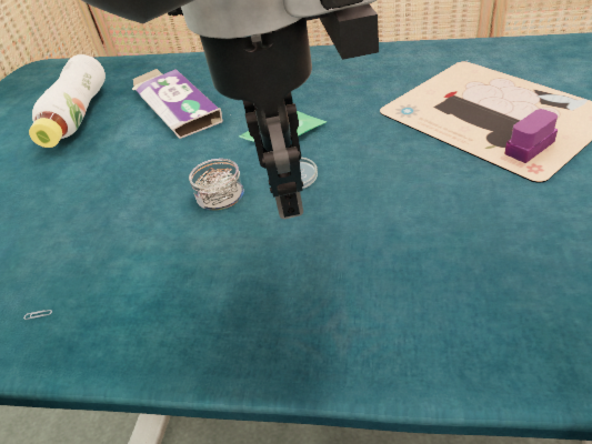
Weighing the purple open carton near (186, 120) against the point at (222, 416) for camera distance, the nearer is the point at (222, 416).
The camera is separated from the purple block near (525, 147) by 57 cm.
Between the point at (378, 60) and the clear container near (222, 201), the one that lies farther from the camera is the point at (378, 60).
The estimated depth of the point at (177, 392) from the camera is 42 cm.
